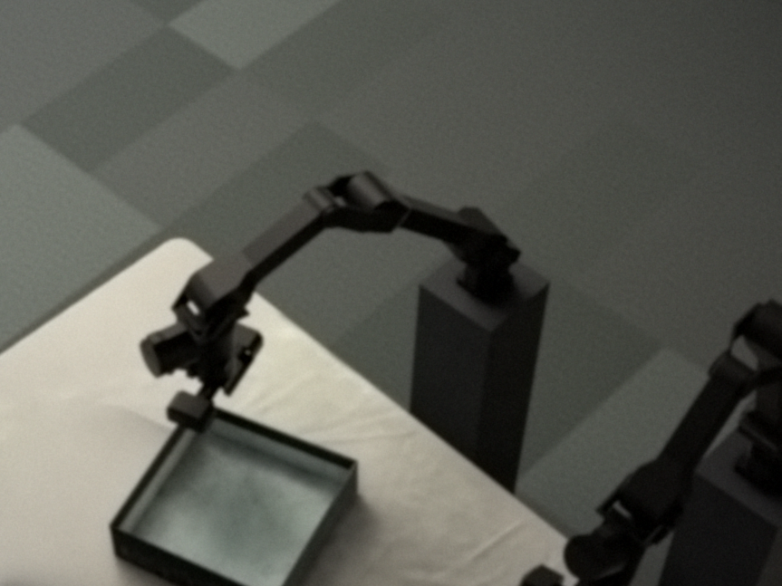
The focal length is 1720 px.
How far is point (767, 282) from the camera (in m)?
3.621
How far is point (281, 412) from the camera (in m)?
2.543
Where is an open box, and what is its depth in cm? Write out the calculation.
Position in the image: (258, 519)
Endpoints: (148, 466), (321, 549)
Apparent size = sqrt((321 - 148)^2 + (549 - 466)^2) = 192 px
Physical size ≈ 27.0 cm
Distance = focal length * physical size / apparent size = 1720 * 27.0 / 192 = 241.9 cm
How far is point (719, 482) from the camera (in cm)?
235.9
